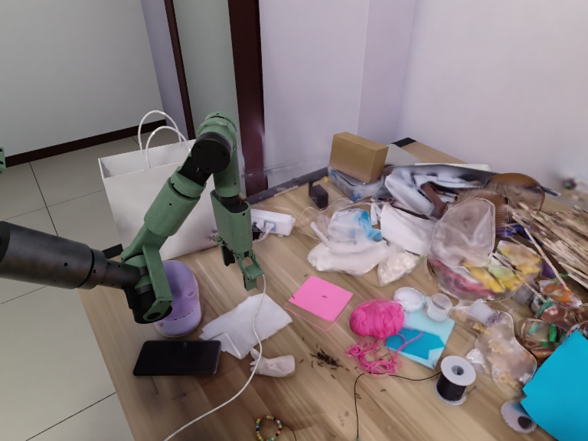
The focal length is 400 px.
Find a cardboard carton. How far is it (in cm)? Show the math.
Position in the image: (353, 161)
Edges: (331, 148), (383, 166)
Size in the image = √((383 − 331)² + (166 − 148)²) = 55 px
Physical size ≈ 17.8 cm
Distance from the camera = focal length × physical size / size in the image = 400 × 17.8 / 55 = 129.5 cm
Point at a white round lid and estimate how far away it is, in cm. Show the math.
Position in the image: (412, 303)
Edges: (398, 288), (420, 308)
Size in the image = √((420 − 398)² + (308 − 288)²) = 30 px
Physical size ≈ 7.1 cm
Distance from the camera = focal length × physical size / size in the image = 400 × 7.1 / 30 = 94.7 cm
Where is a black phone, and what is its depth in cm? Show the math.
Position in the image: (164, 362)
Edges: (137, 357), (218, 357)
Size in the image = 218 − 137 = 81 px
Physical size ≈ 16.5 cm
Distance from the camera = focal length × physical size / size in the image = 400 × 16.5 / 81 = 81.5 cm
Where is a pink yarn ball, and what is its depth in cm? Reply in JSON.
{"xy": [374, 316], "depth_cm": 82.3}
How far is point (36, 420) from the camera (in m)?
1.460
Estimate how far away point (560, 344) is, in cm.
78.3
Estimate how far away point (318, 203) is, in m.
1.238
